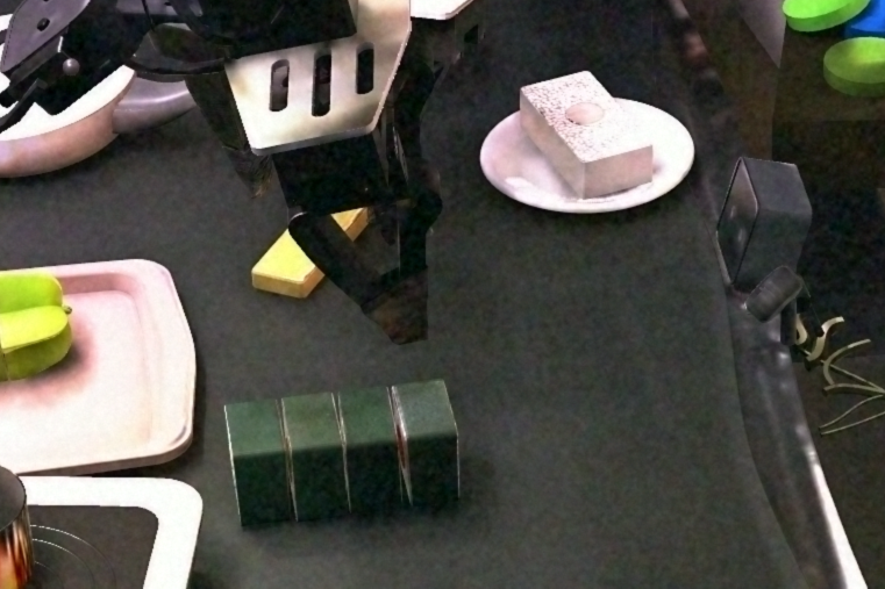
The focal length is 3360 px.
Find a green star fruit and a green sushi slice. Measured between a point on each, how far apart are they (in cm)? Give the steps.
Green star fruit: pixel (43, 342), depth: about 144.0 cm
Green sushi slice: pixel (368, 488), depth: about 135.5 cm
Difference across the image: about 15.3 cm
Depth difference = 144.0 - 135.5 = 8.5 cm
Straight-line distance = sqrt(difference across the image^2 + depth difference^2) = sqrt(15.3^2 + 8.5^2) = 17.5 cm
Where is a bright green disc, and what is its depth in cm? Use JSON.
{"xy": [836, 0], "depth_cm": 190.3}
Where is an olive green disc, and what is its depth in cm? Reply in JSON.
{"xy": [862, 58], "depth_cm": 187.1}
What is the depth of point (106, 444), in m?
1.41
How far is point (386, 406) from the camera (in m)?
1.36
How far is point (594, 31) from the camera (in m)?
1.68
